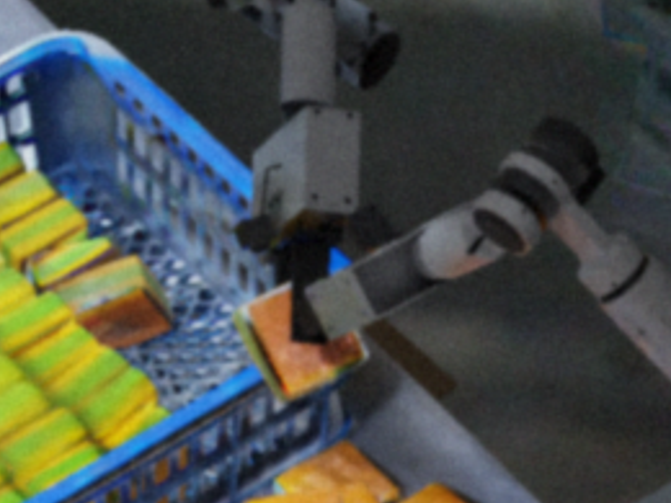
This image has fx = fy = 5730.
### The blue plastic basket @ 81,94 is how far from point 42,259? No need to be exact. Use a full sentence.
The distance separating point 42,259 and the blue plastic basket @ 81,94 is roughly 0.2 meters.

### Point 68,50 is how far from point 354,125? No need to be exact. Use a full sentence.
The distance separating point 354,125 and point 68,50 is roughly 0.5 meters.

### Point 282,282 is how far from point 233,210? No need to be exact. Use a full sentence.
The distance separating point 233,210 and point 282,282 is roughly 0.3 meters.

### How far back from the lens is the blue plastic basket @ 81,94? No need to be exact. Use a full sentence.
From where the picture was taken, the blue plastic basket @ 81,94 is about 4.9 meters away.

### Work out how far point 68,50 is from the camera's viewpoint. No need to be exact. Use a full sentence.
Point 68,50 is at a depth of 4.8 meters.

